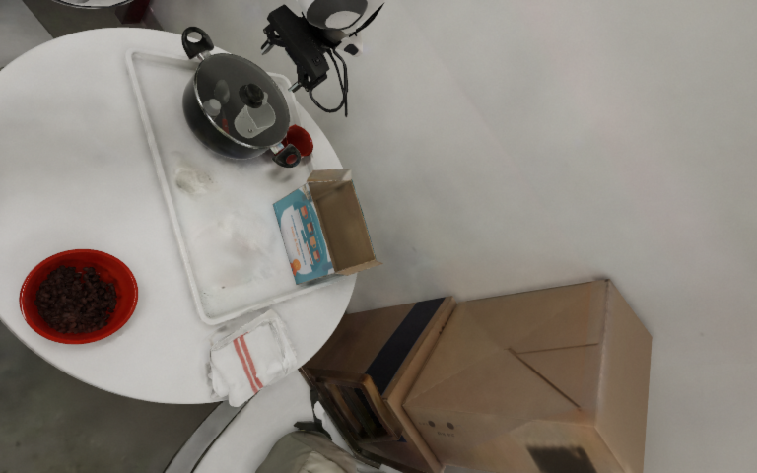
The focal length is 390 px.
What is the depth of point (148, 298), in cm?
78.3
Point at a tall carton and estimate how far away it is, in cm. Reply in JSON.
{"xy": [560, 366], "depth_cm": 100.4}
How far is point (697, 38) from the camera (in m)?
0.85
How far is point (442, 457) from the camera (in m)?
1.22
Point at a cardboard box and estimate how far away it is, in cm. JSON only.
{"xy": [328, 245], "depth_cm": 115.4}
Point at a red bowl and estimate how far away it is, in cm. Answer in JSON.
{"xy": [80, 260], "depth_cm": 69.3}
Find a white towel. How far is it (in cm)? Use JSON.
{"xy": [240, 359], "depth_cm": 83.8}
